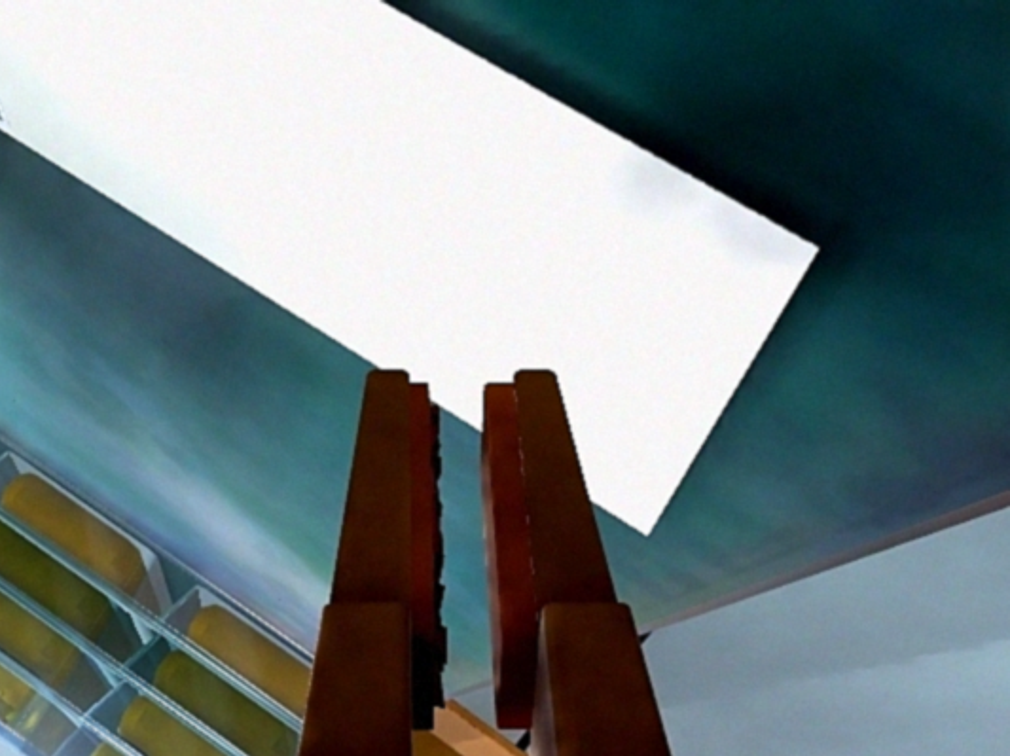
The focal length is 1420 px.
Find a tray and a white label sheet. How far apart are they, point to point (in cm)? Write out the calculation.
Tray: at (133, 558), depth ≈ 53.8 cm
White label sheet: at (349, 228), depth ≈ 20.3 cm
Difference across the image ≈ 13.0 cm
Depth difference = 53.8 − 20.3 = 33.5 cm
Total distance = √(difference across the image² + depth difference²) = √(13.0² + 33.5²) = 35.9 cm
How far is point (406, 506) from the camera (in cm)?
12.8
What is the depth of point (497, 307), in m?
0.20
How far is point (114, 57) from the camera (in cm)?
20.4
